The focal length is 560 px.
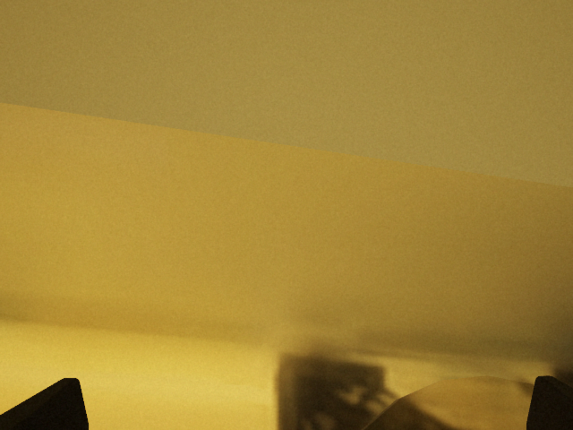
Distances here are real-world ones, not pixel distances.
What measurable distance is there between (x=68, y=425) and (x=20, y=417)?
1.7 centimetres

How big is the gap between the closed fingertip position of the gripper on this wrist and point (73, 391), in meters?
0.045

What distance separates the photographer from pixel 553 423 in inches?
3.95

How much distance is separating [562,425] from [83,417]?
9.0cm

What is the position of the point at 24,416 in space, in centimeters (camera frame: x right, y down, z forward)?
(-4.2, 3.2, 9.0)

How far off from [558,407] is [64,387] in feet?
0.292

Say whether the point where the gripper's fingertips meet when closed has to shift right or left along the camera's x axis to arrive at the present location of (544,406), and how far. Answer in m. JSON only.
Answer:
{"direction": "right", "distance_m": 0.044}

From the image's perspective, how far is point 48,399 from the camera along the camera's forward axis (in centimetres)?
9.7

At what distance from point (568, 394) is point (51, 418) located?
0.090 m

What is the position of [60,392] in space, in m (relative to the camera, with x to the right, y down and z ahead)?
(-0.041, 0.032, 0.101)

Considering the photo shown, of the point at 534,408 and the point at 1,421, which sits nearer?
the point at 1,421

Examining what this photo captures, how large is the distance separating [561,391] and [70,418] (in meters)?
0.090

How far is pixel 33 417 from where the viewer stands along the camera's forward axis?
9.1 cm

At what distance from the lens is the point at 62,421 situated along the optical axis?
10.2cm

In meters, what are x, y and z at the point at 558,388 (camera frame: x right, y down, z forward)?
(0.048, 0.031, 0.100)

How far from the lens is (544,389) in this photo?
0.104m

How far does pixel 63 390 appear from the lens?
102 millimetres

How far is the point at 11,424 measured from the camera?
87mm

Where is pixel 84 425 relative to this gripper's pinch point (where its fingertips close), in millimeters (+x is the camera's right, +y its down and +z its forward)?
(-44, 5, 0)

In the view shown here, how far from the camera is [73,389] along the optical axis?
107 mm

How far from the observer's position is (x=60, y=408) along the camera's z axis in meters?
0.101
